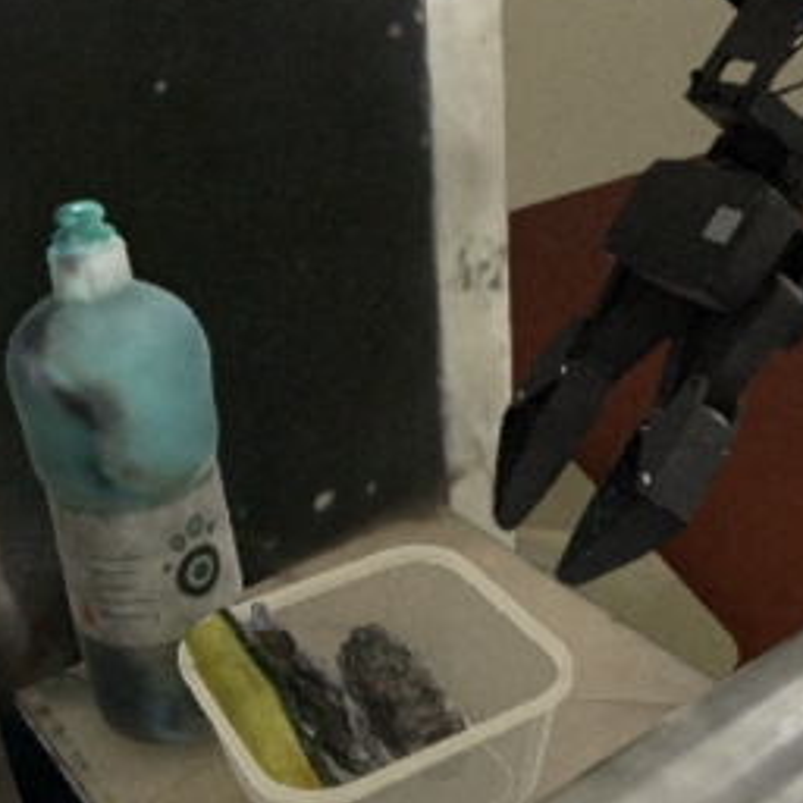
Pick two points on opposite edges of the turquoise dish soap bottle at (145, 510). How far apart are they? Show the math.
Physical size ≈ 7.4 cm
Opposite edges: (57, 533), (222, 492)
Size in the image = √((222 - 57)² + (533 - 492)²) = 170 px
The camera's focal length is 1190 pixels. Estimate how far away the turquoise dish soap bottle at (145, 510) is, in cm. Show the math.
Distance from the camera = focal length × physical size / size in the image = 1190 × 7.4 / 170 = 51.8 cm
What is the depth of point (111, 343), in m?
0.48
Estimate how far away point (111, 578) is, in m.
0.53
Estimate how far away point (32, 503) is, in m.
0.59
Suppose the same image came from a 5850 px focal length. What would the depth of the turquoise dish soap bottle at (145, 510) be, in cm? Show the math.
Distance from the camera = focal length × physical size / size in the image = 5850 × 7.4 / 170 = 254.6 cm
